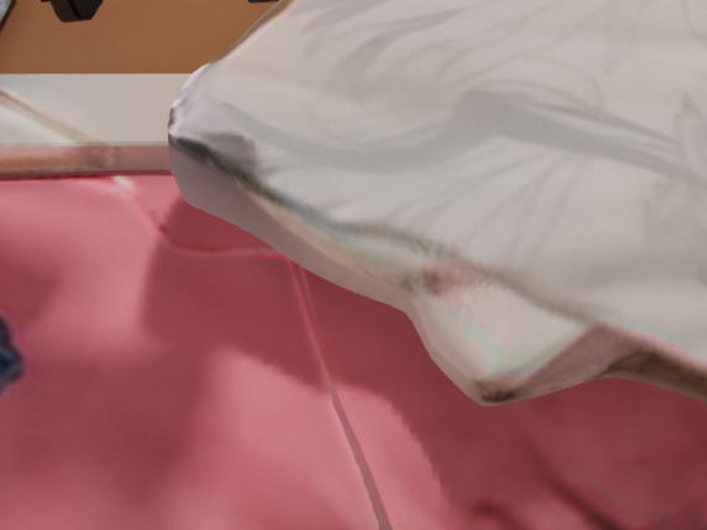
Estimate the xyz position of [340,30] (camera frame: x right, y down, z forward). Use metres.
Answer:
(-0.004, -0.075, 0.361)

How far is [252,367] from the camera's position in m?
0.33

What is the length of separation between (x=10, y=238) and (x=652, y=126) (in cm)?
20.0

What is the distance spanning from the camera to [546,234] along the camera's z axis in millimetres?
311

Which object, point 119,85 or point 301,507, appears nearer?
point 301,507

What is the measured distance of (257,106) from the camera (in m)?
0.33

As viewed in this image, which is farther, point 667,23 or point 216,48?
point 216,48

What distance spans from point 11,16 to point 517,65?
7.77 inches

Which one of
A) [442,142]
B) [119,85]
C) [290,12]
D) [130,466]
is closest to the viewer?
[130,466]

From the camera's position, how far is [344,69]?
13.67 inches

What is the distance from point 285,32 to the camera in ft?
1.18

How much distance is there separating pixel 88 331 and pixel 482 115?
0.435ft

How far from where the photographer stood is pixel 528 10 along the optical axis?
37.8 centimetres

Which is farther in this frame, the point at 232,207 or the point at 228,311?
the point at 228,311

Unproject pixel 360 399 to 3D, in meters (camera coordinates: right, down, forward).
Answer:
(0.002, 0.039, 0.325)

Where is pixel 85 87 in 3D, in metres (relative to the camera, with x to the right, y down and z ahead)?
(-0.094, -0.062, 0.397)

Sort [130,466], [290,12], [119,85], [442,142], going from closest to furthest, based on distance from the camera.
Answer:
[130,466]
[442,142]
[290,12]
[119,85]

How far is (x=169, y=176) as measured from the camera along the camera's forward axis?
1.261ft

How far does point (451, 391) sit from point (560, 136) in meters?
0.08

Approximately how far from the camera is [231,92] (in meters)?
0.33

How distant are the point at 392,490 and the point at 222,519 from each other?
47mm

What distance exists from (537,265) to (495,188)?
27mm

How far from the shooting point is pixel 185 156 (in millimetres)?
310
